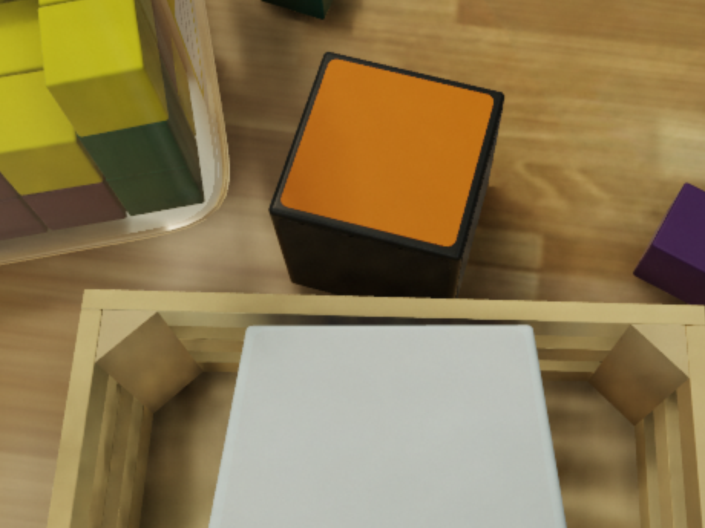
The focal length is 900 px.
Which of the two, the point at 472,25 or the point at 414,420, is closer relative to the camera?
the point at 414,420

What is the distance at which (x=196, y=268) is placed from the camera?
30.0 cm

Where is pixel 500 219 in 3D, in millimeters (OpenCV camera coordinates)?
(50, -15, 301)

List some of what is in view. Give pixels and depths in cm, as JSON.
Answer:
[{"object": "purple cube", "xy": [676, 250], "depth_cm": 26.6}, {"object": "white cube", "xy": [393, 508], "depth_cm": 17.7}]

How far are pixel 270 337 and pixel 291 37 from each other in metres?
0.15

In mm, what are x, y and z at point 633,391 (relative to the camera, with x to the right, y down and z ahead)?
(80, 36, 251)

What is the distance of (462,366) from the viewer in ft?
0.68

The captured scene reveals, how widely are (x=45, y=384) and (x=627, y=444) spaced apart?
0.595 feet

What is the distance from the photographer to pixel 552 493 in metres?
0.18

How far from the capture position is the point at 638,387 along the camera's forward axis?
24.7cm

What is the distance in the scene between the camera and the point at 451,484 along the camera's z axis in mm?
181

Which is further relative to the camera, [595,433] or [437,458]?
[595,433]

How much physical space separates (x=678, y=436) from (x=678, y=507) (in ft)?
0.06

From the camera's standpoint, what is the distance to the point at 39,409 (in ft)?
0.93

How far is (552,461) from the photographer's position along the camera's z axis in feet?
0.61

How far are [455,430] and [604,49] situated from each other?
18.8cm

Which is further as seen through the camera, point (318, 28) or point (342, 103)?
point (318, 28)

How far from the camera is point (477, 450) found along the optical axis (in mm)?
188
